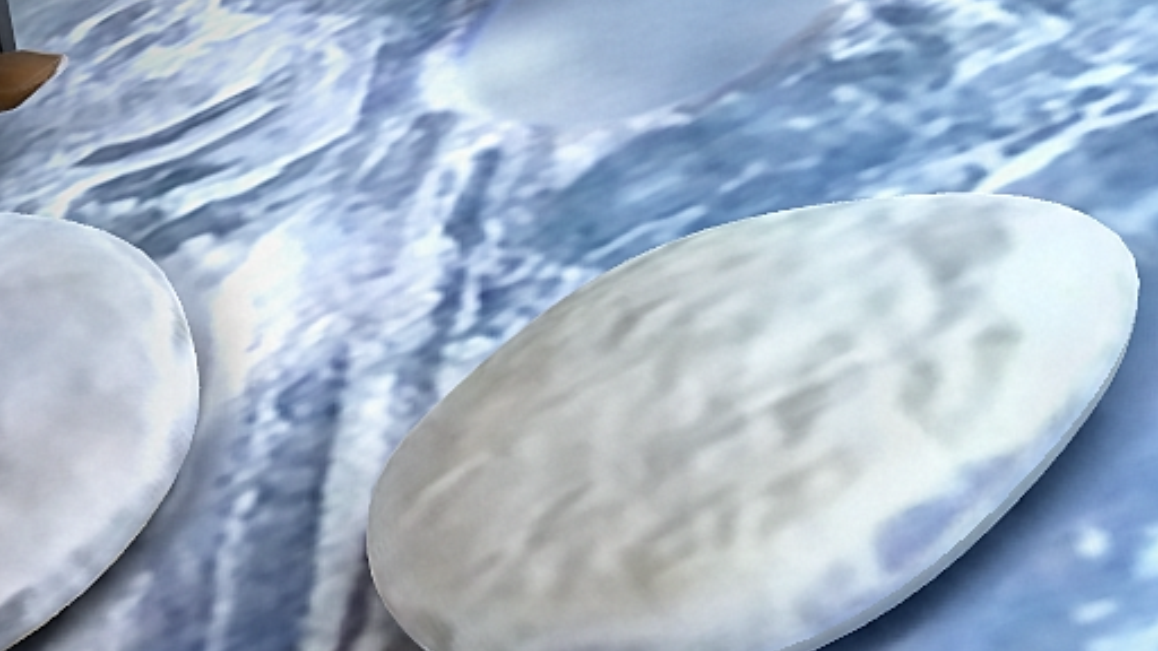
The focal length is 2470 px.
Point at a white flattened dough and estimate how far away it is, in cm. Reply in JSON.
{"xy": [684, 500], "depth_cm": 32.3}
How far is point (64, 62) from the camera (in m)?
0.520
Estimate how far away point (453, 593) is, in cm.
32.6
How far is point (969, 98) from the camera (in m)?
0.416
